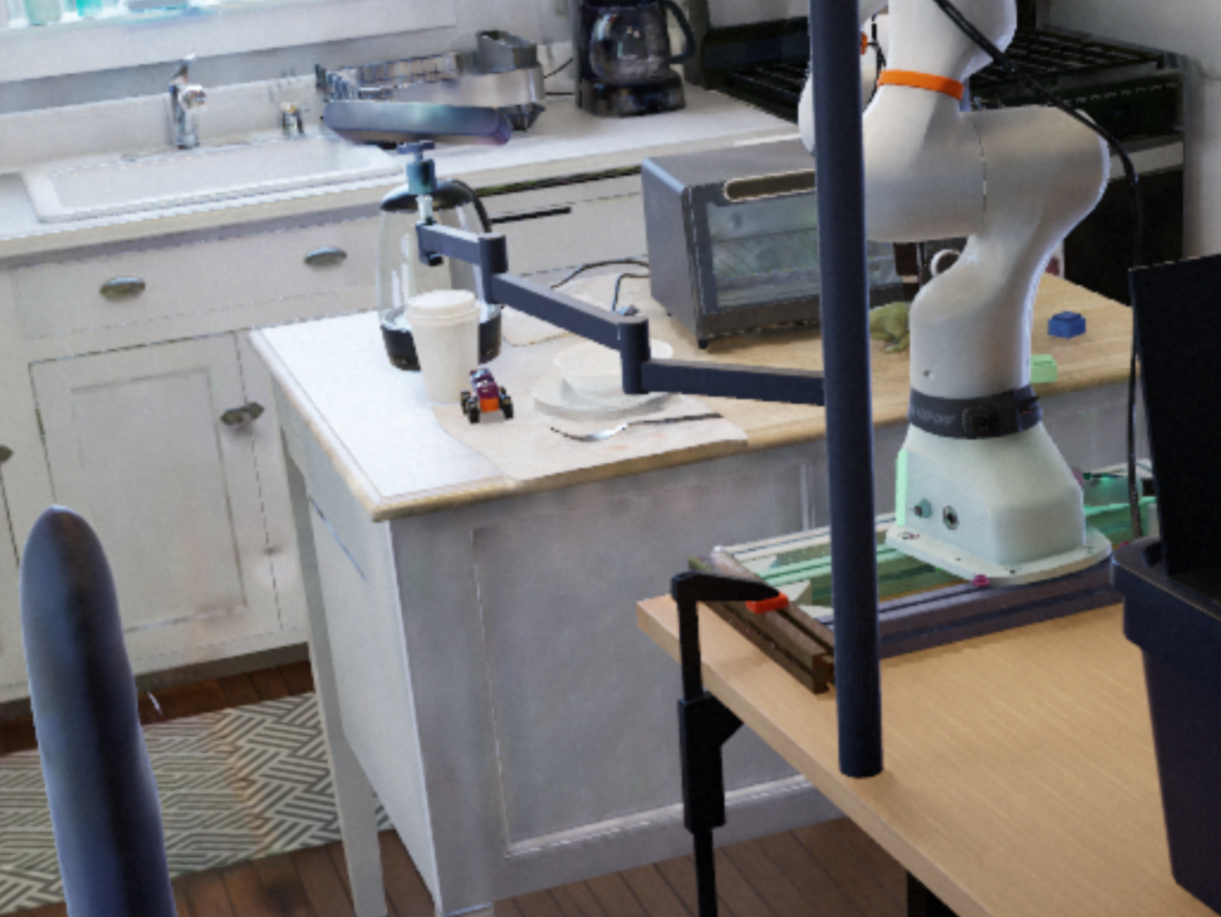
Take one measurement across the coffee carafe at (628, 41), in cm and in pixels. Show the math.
Physical size ≈ 20.4 cm
Edges: (591, 48), (693, 30)
Apparent size = √((693 - 591)² + (48 - 30)²) = 104 px
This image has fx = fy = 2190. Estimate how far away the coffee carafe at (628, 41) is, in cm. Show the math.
Depth = focal length · physical size / apparent size = 2190 · 20.4 / 104 = 429.6 cm
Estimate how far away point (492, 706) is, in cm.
243.5
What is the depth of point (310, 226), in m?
3.825
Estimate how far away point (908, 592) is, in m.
2.062
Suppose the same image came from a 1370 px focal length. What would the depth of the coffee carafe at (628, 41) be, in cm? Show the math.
Depth = focal length · physical size / apparent size = 1370 · 20.4 / 104 = 268.7 cm
